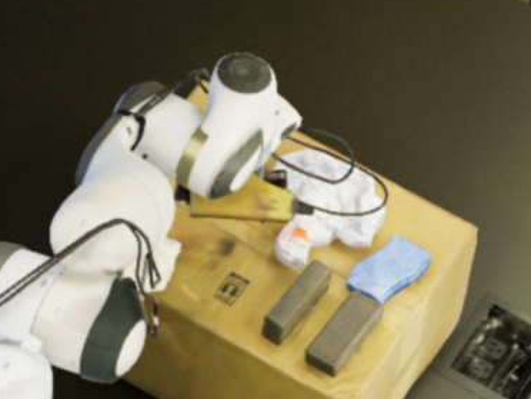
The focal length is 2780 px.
Input: Would you mind estimating how wide the duster at (356, 323) is?
A: 0.05 meters
B: 0.03 meters
Output: A: 0.05 meters
Input: Tell me how far into the scene the duster at (356, 323) sits, measured from the camera.
A: 1.79 meters
B: 0.41 meters
C: 3.75 meters
D: 0.85 meters
Output: C: 3.75 meters
Input: How long do you think the duster at (356, 323) is?
A: 0.13 meters
B: 0.03 meters
C: 0.06 meters
Output: A: 0.13 meters
